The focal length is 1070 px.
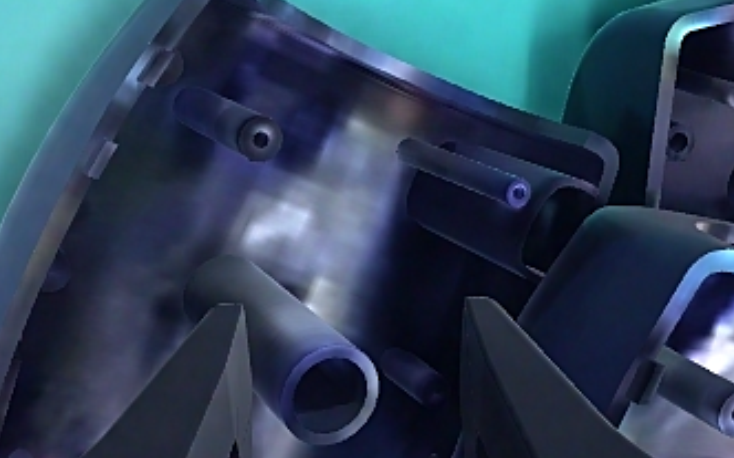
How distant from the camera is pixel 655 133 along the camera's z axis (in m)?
0.207

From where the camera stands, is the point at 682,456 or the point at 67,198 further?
the point at 682,456

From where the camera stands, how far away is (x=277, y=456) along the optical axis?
241 millimetres

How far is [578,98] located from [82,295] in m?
0.114

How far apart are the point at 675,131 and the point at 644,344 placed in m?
0.091

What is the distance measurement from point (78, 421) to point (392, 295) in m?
0.072

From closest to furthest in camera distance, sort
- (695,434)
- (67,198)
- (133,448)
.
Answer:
1. (133,448)
2. (67,198)
3. (695,434)

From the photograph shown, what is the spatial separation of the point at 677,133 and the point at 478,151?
46 mm

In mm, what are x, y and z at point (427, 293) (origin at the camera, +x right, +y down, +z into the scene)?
(14, 14, 239)

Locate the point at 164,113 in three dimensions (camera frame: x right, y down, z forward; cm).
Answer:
(-3.9, -2.2, 20.8)

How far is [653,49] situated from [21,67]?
5.02 inches

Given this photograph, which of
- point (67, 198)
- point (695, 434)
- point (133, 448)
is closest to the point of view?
point (133, 448)

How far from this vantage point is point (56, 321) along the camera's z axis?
0.695ft

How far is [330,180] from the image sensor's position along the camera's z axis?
0.232 m

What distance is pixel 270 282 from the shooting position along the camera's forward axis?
0.214m

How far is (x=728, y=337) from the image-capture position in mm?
214

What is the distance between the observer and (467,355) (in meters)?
0.111

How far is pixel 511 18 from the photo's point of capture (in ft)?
0.845

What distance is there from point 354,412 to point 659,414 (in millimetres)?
68

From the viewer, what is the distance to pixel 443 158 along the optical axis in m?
0.217

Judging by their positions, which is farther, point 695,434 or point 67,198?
point 695,434

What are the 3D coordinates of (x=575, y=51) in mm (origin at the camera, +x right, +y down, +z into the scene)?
(52, -44, 264)

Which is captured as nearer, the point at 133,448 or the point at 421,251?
the point at 133,448
